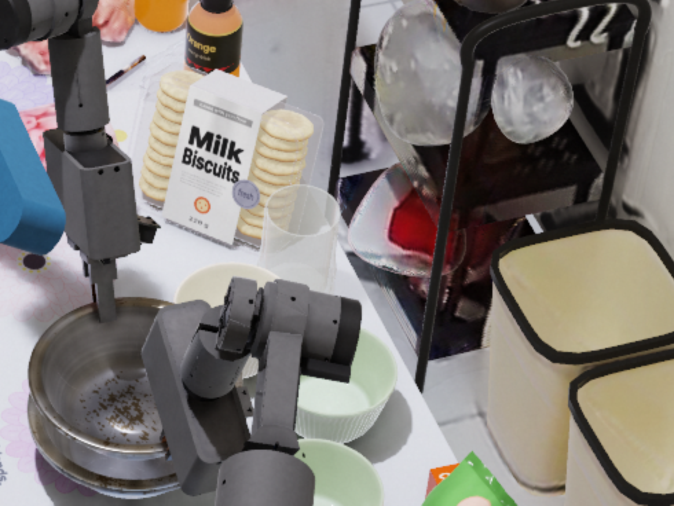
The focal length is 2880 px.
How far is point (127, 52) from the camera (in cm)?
300.4
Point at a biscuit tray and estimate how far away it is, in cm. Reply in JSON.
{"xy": [193, 149], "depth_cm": 278.0}
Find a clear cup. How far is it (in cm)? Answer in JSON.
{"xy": [295, 242], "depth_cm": 266.3}
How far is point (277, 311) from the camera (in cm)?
217.2
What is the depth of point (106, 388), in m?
2.568
